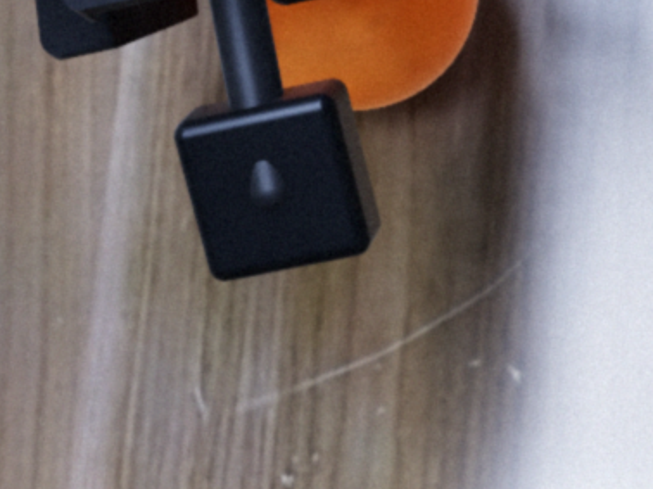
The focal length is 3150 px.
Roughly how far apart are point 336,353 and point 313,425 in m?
0.022

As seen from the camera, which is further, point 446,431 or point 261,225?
point 446,431

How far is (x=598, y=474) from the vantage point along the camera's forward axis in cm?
89.3

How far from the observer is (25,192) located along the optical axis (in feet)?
3.142

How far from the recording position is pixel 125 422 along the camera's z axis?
0.935 m

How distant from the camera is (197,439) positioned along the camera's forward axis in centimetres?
92.8

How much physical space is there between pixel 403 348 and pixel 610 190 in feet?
0.248

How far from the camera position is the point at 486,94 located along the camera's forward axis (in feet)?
3.027

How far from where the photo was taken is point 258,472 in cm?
92.1

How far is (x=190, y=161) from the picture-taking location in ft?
2.541

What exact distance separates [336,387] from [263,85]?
6.65 inches

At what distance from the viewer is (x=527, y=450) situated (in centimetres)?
90.0

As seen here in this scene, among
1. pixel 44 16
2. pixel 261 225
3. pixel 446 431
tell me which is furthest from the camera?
pixel 446 431

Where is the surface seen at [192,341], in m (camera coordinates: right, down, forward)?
(-0.040, 0.029, 0.934)

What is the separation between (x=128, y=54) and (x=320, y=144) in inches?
7.92

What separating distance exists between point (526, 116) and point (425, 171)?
0.110ft

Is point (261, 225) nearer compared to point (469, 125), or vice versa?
point (261, 225)

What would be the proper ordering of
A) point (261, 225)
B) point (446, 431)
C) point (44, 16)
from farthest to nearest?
1. point (446, 431)
2. point (44, 16)
3. point (261, 225)

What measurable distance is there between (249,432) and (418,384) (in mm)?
53

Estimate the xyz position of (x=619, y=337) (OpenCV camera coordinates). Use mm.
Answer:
(84, 27, 898)

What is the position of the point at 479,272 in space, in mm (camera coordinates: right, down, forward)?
(44, 8, 913)

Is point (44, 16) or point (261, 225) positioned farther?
point (44, 16)

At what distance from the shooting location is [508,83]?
0.921m
